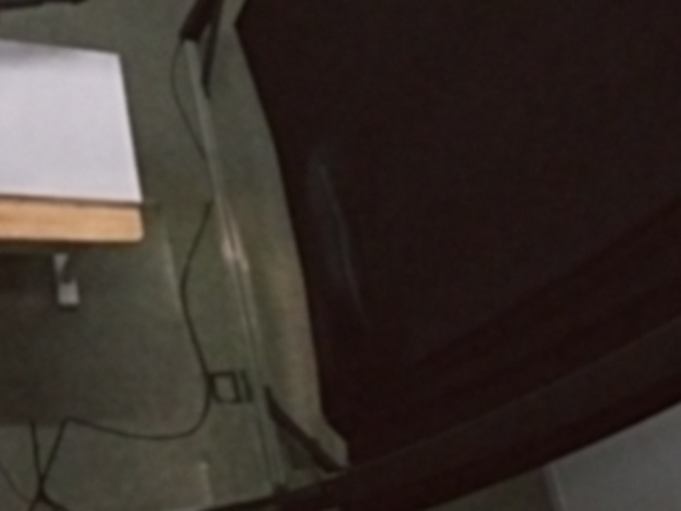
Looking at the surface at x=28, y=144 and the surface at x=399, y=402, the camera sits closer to the surface at x=28, y=144.
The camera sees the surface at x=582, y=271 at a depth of one hundred twenty-seven centimetres.
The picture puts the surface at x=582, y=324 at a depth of one hundred twenty-eight centimetres.
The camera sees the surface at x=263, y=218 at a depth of two hundred forty-nine centimetres.
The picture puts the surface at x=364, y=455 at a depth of one hundred ninety-three centimetres.
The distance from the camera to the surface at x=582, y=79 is one hundred twenty-eight centimetres.
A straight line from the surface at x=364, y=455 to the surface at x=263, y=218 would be one hundred two centimetres long.
